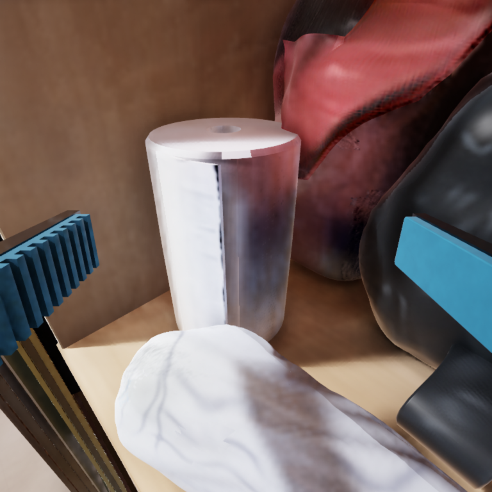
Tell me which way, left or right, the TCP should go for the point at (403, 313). right
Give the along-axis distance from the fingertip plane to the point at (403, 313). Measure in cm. 4.8
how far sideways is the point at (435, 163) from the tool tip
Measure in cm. right 8.1
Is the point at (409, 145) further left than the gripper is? no
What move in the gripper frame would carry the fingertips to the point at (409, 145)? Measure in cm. right 10.0, up 2.0, forward 10.5
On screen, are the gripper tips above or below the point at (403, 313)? above
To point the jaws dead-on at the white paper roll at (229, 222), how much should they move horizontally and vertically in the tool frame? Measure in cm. left 0.8, down 1.1
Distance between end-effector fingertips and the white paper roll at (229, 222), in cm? 5.1
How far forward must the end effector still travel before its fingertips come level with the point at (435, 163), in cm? 4.5
